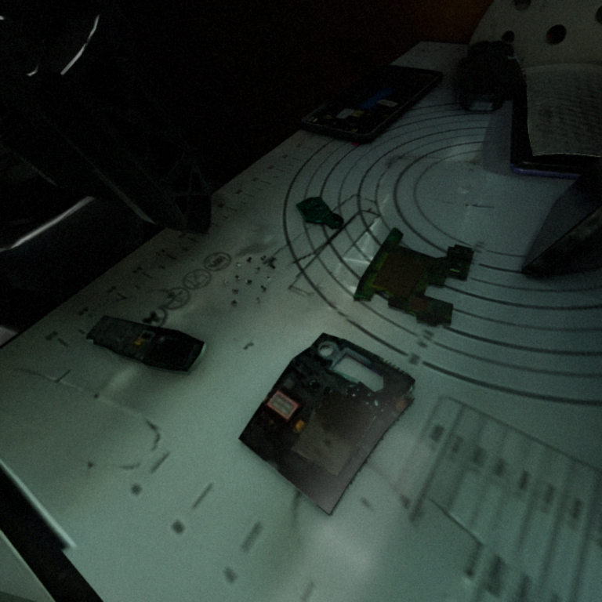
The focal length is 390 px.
A straight line from the green motherboard @ (404, 267) to the dark rectangular plate @ (303, 433) would be 0.111 meters long.
The green motherboard @ (404, 267) sits 0.221 meters from the camera.
Of the pair the dark rectangular plate @ (303, 433) and the black phone chassis @ (362, 102), the one farther out is the black phone chassis.
By my estimate, the dark electronic module @ (159, 342) is 0.201 meters from the camera.
From where the picture was taken, the green circuit board @ (322, 215) is about 0.264 meters away.
Ranking the spot at (103, 66) and the spot at (303, 312) by depth, the farther comes out as the spot at (303, 312).
Taking depth into account, the green circuit board @ (322, 215) and the black phone chassis @ (362, 102) are 0.184 meters apart.
